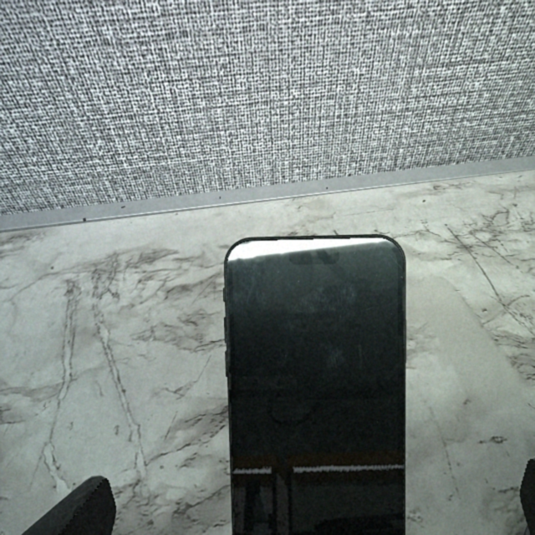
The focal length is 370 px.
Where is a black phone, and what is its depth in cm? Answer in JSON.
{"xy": [345, 342], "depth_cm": 14.8}
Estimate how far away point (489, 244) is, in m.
0.37
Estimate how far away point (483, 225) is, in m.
0.39
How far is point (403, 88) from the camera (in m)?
0.41
